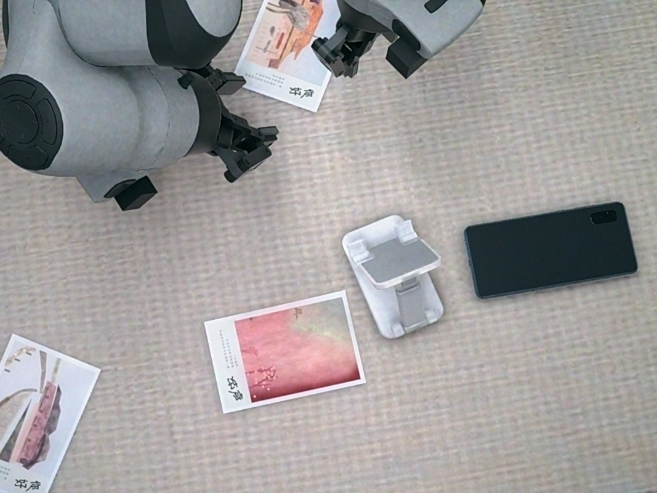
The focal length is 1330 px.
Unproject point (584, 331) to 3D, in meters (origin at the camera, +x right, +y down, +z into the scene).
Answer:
(0.248, 0.083, 1.290)

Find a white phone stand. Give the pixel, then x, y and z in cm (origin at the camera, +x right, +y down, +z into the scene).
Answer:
(409, 306), at (7.6, 5.6, 124.3)

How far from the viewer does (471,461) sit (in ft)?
4.133

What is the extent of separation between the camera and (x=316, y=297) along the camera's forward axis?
1287 mm

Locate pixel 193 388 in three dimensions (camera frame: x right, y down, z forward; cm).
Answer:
(-12.8, 13.5, 126.9)

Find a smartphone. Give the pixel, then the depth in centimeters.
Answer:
(495, 254), 129.4 centimeters

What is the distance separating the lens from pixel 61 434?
125.2 centimetres

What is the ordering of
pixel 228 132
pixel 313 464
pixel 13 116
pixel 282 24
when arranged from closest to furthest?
pixel 13 116 < pixel 228 132 < pixel 313 464 < pixel 282 24

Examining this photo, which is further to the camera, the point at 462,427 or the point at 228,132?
the point at 462,427

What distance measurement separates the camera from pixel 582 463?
49.69 inches

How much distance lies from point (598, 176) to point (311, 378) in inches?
13.77

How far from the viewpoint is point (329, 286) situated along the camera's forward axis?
1.294 meters

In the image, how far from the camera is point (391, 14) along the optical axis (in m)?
1.070

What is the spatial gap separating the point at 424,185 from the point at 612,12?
0.270 meters

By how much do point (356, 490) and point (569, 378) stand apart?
0.232 m

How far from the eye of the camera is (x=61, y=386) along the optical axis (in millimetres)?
1262

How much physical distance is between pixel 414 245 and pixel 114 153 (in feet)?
1.112

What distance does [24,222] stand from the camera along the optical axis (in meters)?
1.300

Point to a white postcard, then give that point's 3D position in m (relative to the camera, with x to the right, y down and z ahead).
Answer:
[37,389], at (-0.274, 0.134, 1.261)

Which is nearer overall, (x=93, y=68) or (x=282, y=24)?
(x=93, y=68)
